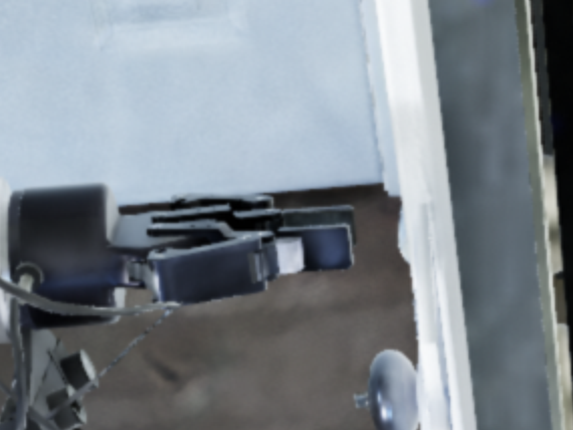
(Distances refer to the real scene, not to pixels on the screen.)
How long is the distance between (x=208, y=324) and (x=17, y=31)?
1.095ft

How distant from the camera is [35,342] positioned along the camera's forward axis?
1.693 m

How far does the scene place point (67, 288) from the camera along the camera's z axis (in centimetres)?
165.9

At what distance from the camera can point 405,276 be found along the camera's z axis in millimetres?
3080

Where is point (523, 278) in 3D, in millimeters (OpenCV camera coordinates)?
(116, 31, 1573)

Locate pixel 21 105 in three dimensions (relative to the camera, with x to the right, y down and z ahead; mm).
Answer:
(-252, -104, 3070)

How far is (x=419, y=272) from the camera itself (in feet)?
4.387

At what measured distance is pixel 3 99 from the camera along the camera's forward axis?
306.4 cm

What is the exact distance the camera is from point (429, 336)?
1312 mm

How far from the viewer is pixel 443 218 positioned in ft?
4.824

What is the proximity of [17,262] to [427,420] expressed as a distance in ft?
1.121

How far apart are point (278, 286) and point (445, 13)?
65.38 inches

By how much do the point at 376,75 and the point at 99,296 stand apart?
4.554 ft

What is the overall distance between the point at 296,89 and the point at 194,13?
137mm

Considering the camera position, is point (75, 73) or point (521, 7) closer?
point (521, 7)

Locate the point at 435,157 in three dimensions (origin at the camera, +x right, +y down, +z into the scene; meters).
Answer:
(0.066, -0.026, 1.440)

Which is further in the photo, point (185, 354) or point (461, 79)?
point (185, 354)

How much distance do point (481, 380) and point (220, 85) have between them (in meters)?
1.445

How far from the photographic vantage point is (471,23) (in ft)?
4.736

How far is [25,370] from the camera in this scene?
1.672m
